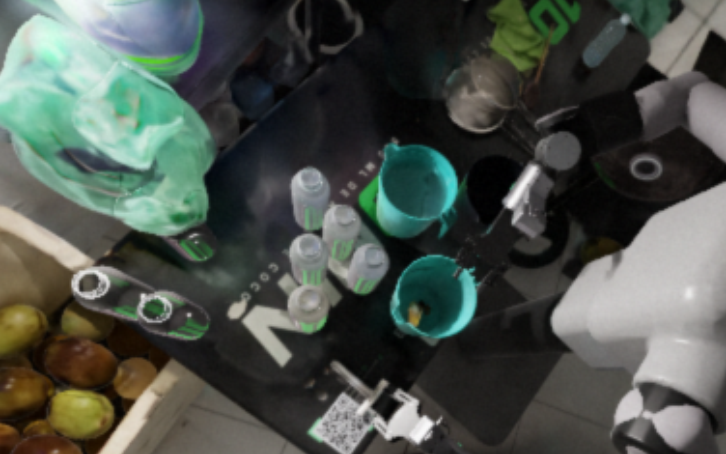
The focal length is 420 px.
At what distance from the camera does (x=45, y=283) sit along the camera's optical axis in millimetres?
1303

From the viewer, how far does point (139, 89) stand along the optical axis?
0.75 m

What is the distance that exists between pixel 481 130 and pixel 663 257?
0.69m

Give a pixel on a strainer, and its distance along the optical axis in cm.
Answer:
(493, 85), 103.6 cm

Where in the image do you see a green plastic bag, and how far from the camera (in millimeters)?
(116, 143), 702 millimeters

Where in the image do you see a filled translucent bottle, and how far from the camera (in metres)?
(348,223), 0.766 metres

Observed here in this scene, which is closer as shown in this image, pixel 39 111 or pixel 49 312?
pixel 39 111

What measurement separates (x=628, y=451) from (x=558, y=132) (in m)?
0.47

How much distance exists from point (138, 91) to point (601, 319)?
74.1 cm

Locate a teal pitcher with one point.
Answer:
(421, 188)

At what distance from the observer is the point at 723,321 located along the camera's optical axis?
1.121 ft

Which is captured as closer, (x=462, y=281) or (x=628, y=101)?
(x=628, y=101)

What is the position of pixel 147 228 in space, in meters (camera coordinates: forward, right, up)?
(0.714, -0.297, -0.014)

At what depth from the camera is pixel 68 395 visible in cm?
119.0

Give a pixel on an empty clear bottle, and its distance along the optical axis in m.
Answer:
(91, 284), 0.786 m

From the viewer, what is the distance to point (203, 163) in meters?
0.79

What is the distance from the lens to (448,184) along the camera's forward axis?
872 mm

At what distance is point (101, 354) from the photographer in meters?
1.20

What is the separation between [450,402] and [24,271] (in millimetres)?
1149

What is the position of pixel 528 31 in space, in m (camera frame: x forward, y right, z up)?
(1.175, 0.473, 0.526)

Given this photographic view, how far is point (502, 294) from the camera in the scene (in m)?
1.37

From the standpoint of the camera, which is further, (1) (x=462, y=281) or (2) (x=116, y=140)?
(1) (x=462, y=281)
